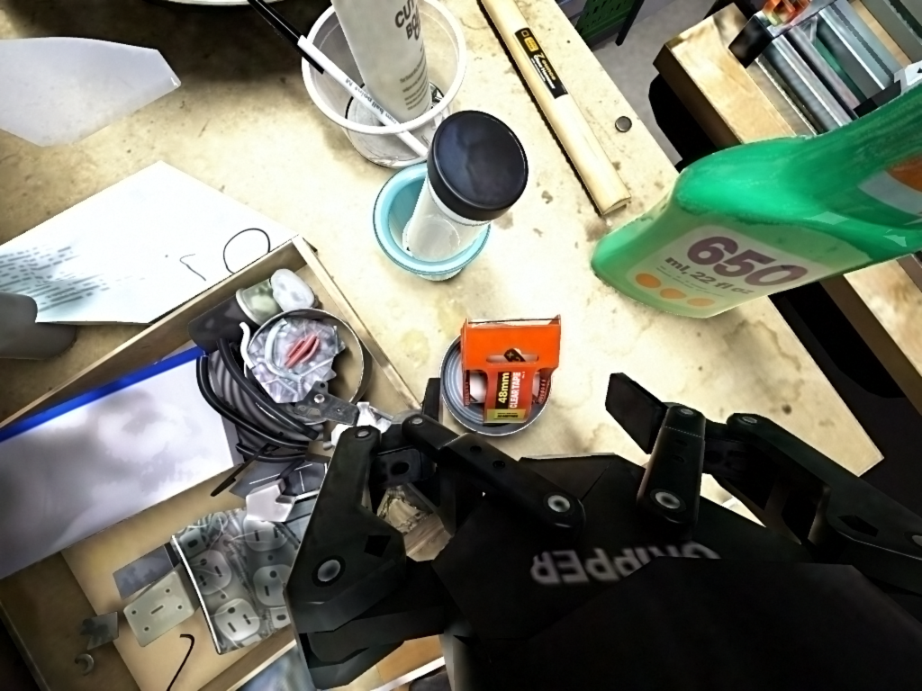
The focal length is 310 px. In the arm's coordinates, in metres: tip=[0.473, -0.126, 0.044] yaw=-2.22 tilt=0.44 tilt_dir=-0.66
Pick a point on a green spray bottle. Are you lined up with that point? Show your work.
Green spray bottle: at (692, 235)
Spot straight below the gripper: (512, 380)
Offset right in the image ~ 0.107 m
Offset up in the image ~ 0.082 m
Image right, in the arm's axes = (cos(yaw), sin(yaw)) = (cos(-2.22), sin(-2.22)) = (-0.605, -0.797)
Image up, in the arm's axes = (-sin(yaw), cos(yaw)) = (0.797, -0.605)
Move = offset right * image right + offset up * image up = 0.107 * (-0.605, -0.797) + 0.082 * (0.797, -0.605) = (0.001, -0.135) m
Goal = tip + move = (0.473, -0.126) + (0.001, -0.135) = (0.474, -0.261) m
Length of the move = sqrt(0.001**2 + (-0.135)**2) = 0.135 m
Lined up (within 0.02 m)? 0.135 >= 0.02, so no
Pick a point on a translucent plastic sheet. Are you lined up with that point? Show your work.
Translucent plastic sheet: at (119, 76)
Spot straight below the gripper: (512, 380)
Offset right in the image ~ -0.323 m
Offset up in the image ~ 0.275 m
Image right, in the arm's axes = (cos(yaw), sin(yaw)) = (cos(-2.22), sin(-2.22)) = (-0.605, -0.797)
Image up, in the arm's axes = (-sin(yaw), cos(yaw)) = (0.797, -0.605)
Move = offset right * image right + offset up * image up = -0.323 * (-0.605, -0.797) + 0.275 * (0.797, -0.605) = (0.415, 0.091) m
Goal = tip + move = (0.473, -0.126) + (0.415, 0.091) = (0.888, -0.035) m
Length of the move = sqrt(0.415**2 + 0.091**2) = 0.425 m
Lined up (within 0.02 m)? 0.425 >= 0.02, so no
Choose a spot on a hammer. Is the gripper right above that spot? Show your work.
Hammer: at (607, 186)
Spot straight below the gripper: (512, 380)
Offset right in the image ~ 0.100 m
Offset up in the image ~ 0.163 m
Image right, in the arm's axes = (cos(yaw), sin(yaw)) = (cos(-2.22), sin(-2.22)) = (-0.605, -0.797)
Image up, in the arm's axes = (-sin(yaw), cos(yaw)) = (0.797, -0.605)
Move = offset right * image right + offset up * image up = 0.100 * (-0.605, -0.797) + 0.163 * (0.797, -0.605) = (0.069, -0.178) m
Goal = tip + move = (0.473, -0.126) + (0.069, -0.178) = (0.542, -0.304) m
Length of the move = sqrt(0.069**2 + (-0.178)**2) = 0.191 m
Lined up (within 0.02 m)? 0.191 >= 0.02, so no
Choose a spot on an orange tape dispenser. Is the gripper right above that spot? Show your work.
Orange tape dispenser: at (528, 349)
Spot straight below the gripper: (512, 380)
Offset right in the image ~ 0.007 m
Offset up in the image ~ 0.018 m
Image right, in the arm's axes = (cos(yaw), sin(yaw)) = (cos(-2.22), sin(-2.22)) = (-0.605, -0.797)
Image up, in the arm's axes = (-sin(yaw), cos(yaw)) = (0.797, -0.605)
Move = offset right * image right + offset up * image up = 0.007 * (-0.605, -0.797) + 0.018 * (0.797, -0.605) = (0.010, -0.016) m
Goal = tip + move = (0.473, -0.126) + (0.010, -0.016) = (0.483, -0.142) m
Length of the move = sqrt(0.010**2 + (-0.016)**2) = 0.019 m
Lined up (within 0.02 m)? 0.019 < 0.02, so yes
